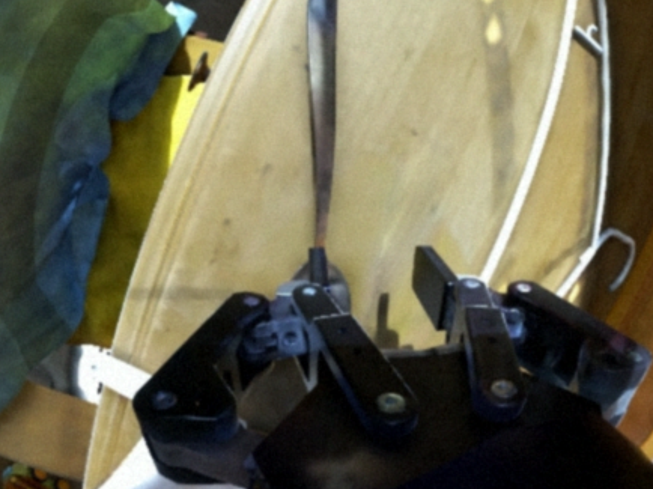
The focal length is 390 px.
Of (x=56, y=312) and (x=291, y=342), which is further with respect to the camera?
(x=56, y=312)

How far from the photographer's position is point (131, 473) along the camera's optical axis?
24.8cm

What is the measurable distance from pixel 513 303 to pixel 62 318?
1.633 feet

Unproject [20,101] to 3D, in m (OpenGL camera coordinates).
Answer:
(-0.251, 0.110, -0.235)

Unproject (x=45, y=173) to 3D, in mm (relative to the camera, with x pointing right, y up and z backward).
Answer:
(-302, 68, -340)

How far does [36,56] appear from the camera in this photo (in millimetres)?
219

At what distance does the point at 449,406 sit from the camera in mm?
81

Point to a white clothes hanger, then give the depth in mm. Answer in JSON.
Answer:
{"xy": [560, 62], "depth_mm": 212}

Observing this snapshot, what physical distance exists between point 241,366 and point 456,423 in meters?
0.07

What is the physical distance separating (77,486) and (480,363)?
684mm

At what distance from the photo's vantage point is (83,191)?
43.7 centimetres

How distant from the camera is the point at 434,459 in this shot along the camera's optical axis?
6.7 centimetres

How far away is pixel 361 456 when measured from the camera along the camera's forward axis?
68 mm

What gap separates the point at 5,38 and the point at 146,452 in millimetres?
311

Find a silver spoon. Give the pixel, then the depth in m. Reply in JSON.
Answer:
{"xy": [316, 47], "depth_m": 0.166}

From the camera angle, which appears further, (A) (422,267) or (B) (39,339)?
(B) (39,339)

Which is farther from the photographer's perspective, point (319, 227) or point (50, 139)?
point (50, 139)

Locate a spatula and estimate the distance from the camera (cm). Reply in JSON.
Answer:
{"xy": [112, 370], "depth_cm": 19.6}

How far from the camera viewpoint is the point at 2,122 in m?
0.23

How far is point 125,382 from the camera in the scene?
20.2 cm
